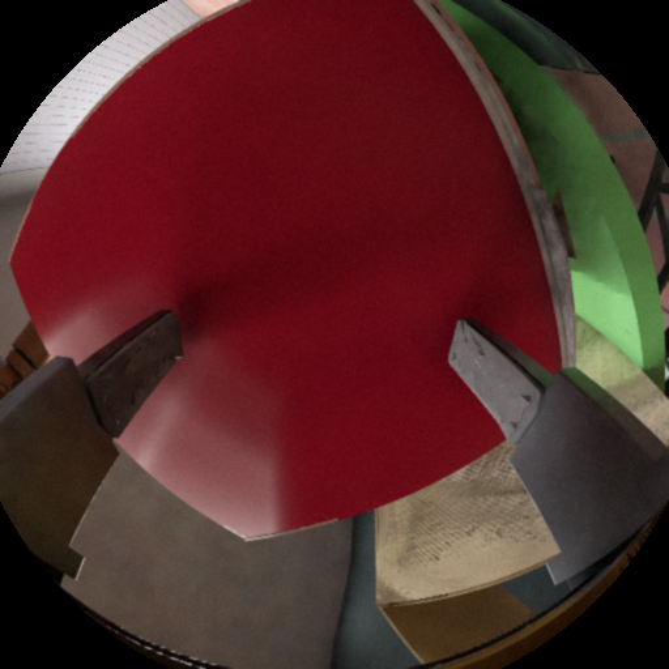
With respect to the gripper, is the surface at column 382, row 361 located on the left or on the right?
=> right
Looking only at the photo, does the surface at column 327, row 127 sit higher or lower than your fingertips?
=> higher
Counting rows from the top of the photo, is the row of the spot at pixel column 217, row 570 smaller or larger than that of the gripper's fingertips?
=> larger
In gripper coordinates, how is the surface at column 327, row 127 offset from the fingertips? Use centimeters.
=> right: 0.4 centimeters; up: 5.9 centimeters; forward: 0.5 centimeters
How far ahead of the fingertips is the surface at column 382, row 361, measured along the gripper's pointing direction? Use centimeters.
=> 0.6 centimeters
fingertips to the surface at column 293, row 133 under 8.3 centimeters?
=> yes
